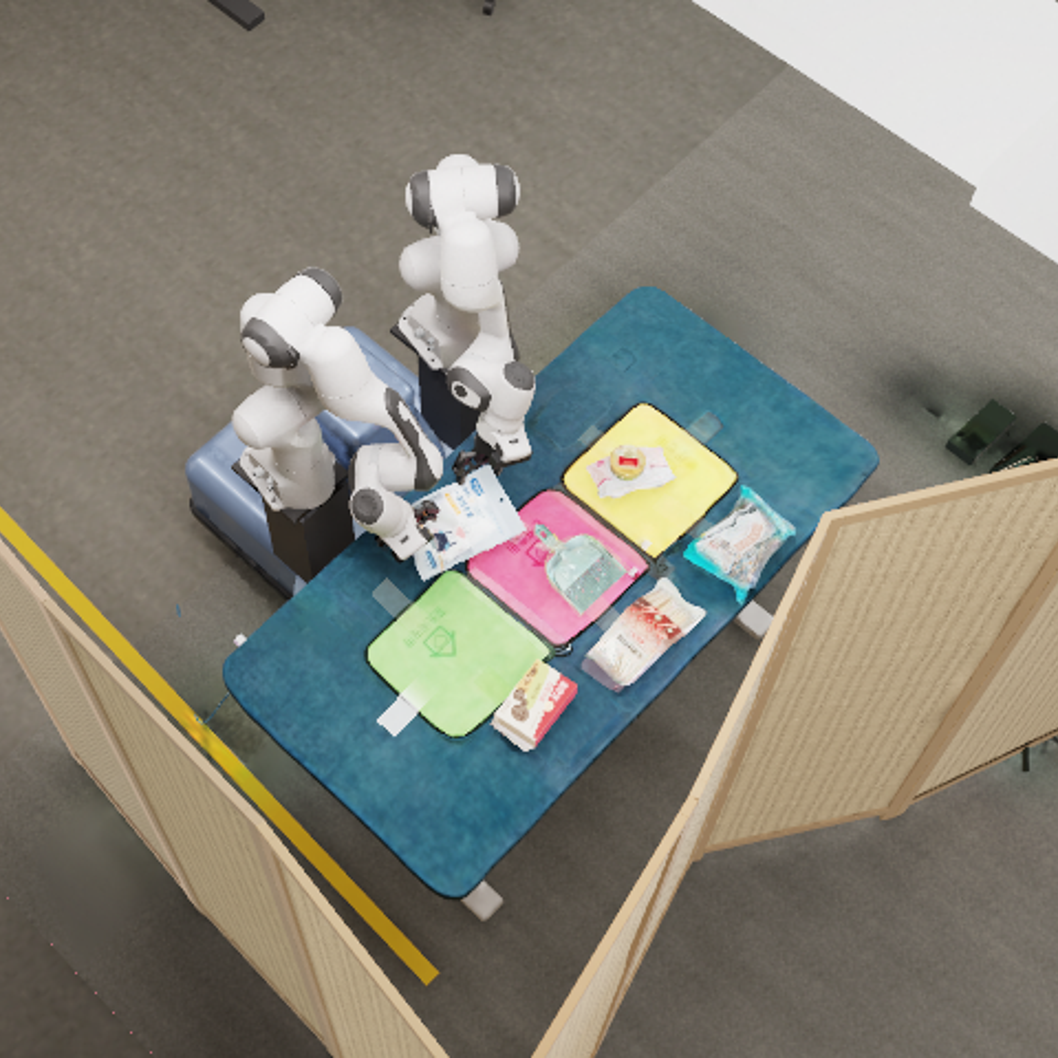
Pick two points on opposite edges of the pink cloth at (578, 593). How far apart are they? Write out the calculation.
True size ≈ 29.0 cm
Edge pixels: (512, 538), (614, 623)
Apparent size = √((614 − 512)² + (623 − 538)²) = 133 px
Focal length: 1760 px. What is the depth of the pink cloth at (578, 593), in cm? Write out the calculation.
Depth = focal length × true size ÷ apparent size = 1760 × 29.0 ÷ 133 = 383.8 cm
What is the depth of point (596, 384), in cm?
397.5
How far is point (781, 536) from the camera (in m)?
3.723
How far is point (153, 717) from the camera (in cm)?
258.1
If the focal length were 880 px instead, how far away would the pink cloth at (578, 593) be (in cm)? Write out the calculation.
Depth = focal length × true size ÷ apparent size = 880 × 29.0 ÷ 133 = 191.9 cm
